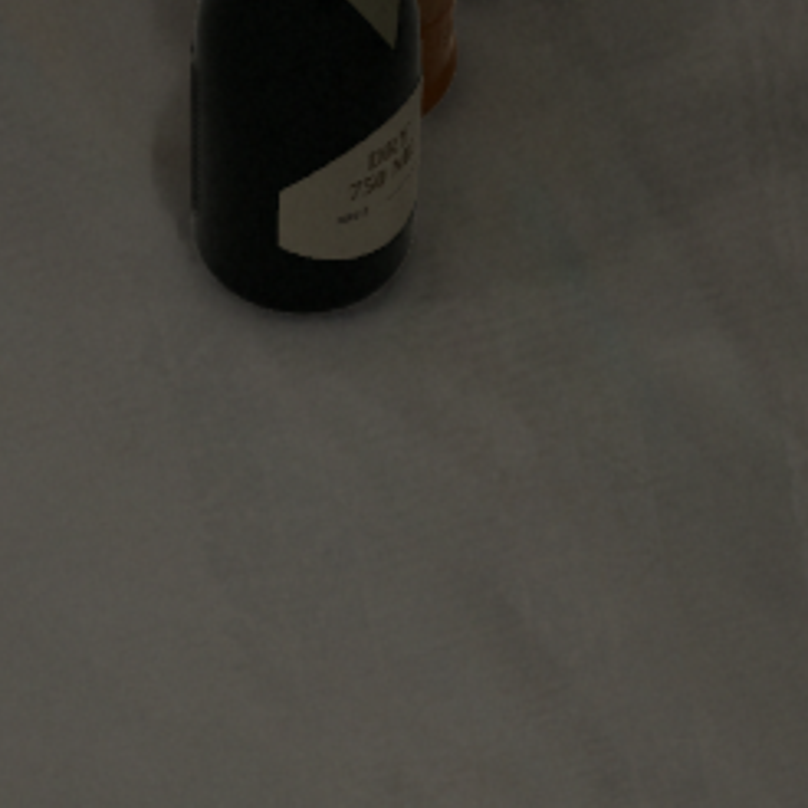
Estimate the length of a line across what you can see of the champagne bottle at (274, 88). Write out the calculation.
Physical size ≈ 8.8 cm
Edge pixels: (191, 88), (422, 88)
Apparent size = 422 - 191 = 231 px
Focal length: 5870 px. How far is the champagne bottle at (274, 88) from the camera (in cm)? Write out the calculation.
Depth = focal length × physical size / apparent size = 5870 × 8.8 / 231 = 223.6 cm
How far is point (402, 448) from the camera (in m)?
2.259
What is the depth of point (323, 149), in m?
2.217
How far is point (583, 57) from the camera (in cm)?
238.7
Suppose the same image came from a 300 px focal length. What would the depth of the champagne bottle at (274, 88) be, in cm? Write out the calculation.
Depth = focal length × physical size / apparent size = 300 × 8.8 / 231 = 11.4 cm
